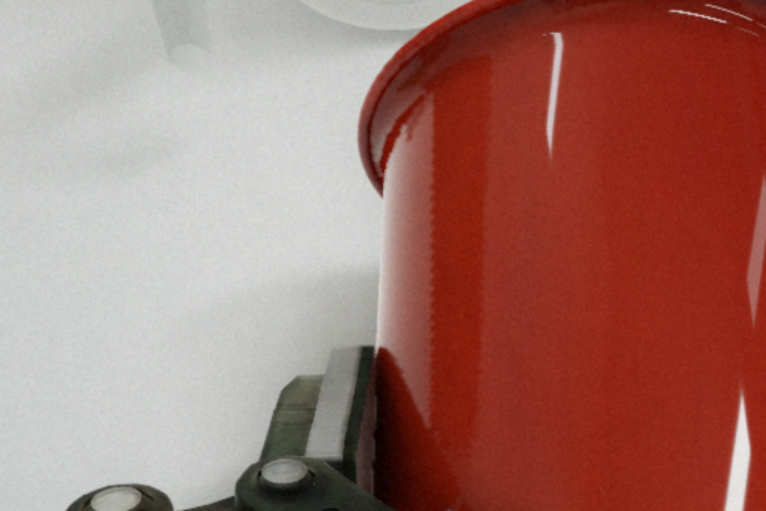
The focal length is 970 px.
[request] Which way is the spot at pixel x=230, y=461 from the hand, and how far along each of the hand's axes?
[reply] Left by 2.9 inches; down by 1.1 inches; forward by 0.5 inches.
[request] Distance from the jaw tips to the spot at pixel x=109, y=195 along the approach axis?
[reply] 2.4 inches.
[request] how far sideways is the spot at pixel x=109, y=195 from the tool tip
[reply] Left by 4.2 inches.
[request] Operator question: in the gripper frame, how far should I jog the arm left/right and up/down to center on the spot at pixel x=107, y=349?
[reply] Left by 4.0 inches; down by 0.4 inches.
